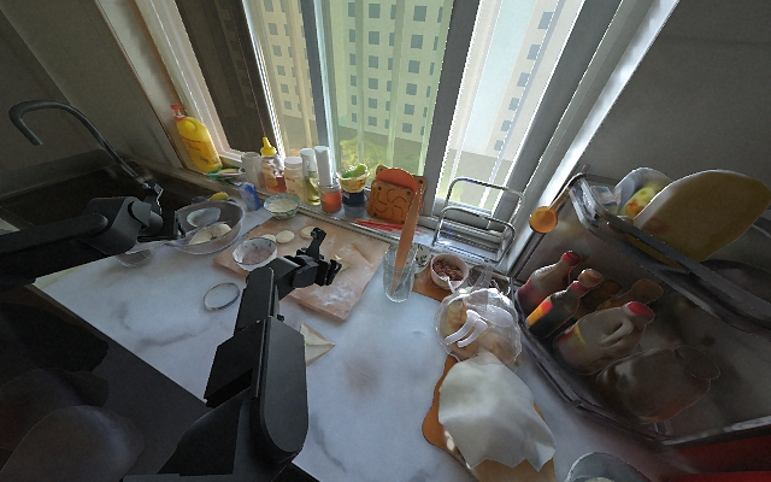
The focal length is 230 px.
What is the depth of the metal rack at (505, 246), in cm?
63.6
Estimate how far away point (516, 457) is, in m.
0.38
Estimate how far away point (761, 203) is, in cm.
26.2
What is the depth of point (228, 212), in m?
0.86
